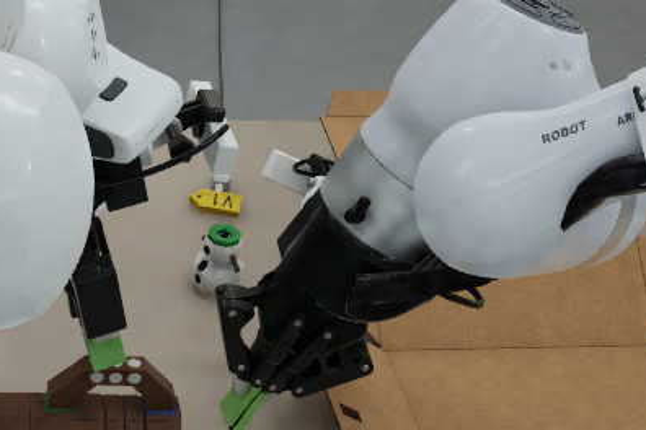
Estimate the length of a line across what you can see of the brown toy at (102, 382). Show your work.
True size ≈ 8.7 cm
Opposite edges: (47, 381), (172, 385)
Apparent size = √((172 - 47)² + (385 - 381)²) = 125 px
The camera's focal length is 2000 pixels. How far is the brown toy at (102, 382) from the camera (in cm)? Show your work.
Distance from the camera = focal length · true size / apparent size = 2000 · 8.7 / 125 = 139.2 cm
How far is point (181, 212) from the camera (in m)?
1.673
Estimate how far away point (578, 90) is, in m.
1.206
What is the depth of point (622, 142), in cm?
109.4
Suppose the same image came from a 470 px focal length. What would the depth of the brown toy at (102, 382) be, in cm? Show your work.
Distance from the camera = focal length · true size / apparent size = 470 · 8.7 / 125 = 32.7 cm
